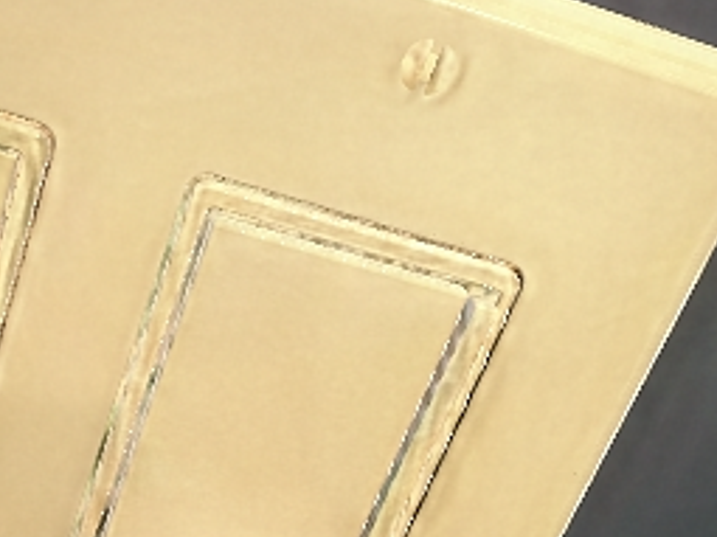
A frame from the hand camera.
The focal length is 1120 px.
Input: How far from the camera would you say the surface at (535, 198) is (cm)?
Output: Depth: 10.8 centimetres.
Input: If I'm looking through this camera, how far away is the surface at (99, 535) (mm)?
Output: Around 112 millimetres.
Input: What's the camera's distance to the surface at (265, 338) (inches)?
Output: 4.2 inches, roughly.
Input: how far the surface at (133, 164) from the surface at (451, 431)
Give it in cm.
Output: It comes to 4.2 centimetres.
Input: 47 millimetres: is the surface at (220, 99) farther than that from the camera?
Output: Yes
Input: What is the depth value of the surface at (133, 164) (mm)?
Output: Depth: 99 millimetres.
